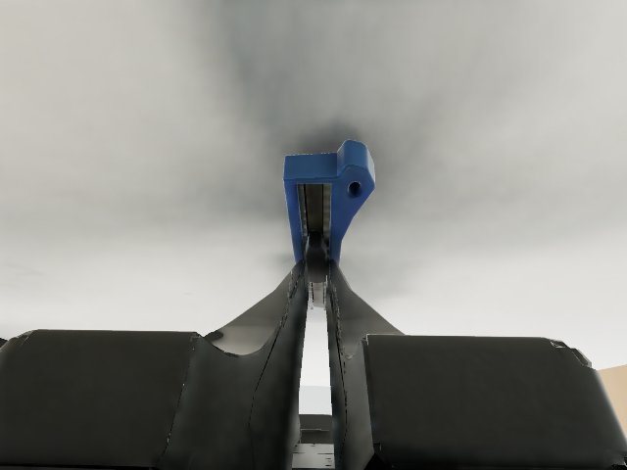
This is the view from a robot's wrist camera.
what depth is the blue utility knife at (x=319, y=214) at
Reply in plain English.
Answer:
Approximately 12.8 cm.
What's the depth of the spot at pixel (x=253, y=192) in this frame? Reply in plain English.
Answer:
Estimated at 14.7 cm.
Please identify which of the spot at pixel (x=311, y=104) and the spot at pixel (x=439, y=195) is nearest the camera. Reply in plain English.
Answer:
Going with the spot at pixel (x=311, y=104).
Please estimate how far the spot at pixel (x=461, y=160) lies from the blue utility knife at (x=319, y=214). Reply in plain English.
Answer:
They're about 4.9 cm apart.
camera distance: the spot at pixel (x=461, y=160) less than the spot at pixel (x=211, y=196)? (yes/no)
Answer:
Yes
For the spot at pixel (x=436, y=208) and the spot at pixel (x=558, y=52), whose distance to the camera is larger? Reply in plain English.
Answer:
My answer is the spot at pixel (x=436, y=208).
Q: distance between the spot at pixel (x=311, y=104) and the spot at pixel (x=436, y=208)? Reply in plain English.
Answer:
Approximately 7.2 cm.
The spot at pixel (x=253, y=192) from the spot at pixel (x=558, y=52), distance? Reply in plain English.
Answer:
About 10.2 cm, straight-line.
